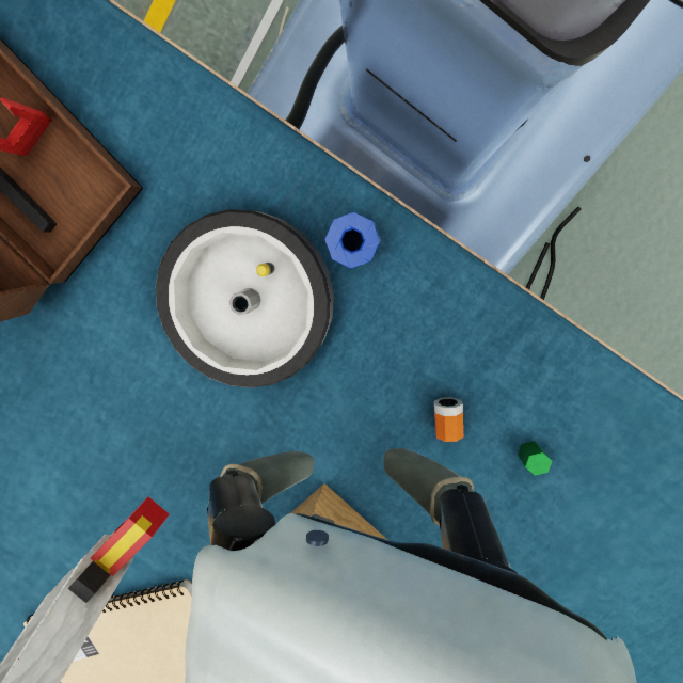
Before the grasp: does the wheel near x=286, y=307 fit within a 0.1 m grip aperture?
No

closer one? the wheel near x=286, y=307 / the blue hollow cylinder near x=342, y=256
The blue hollow cylinder

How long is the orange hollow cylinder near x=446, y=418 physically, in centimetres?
~3.7 cm

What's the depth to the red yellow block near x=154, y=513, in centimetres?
~22.8 cm

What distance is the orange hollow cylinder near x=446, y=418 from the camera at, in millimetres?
~331 mm

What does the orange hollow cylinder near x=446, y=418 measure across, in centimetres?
~2.3 cm

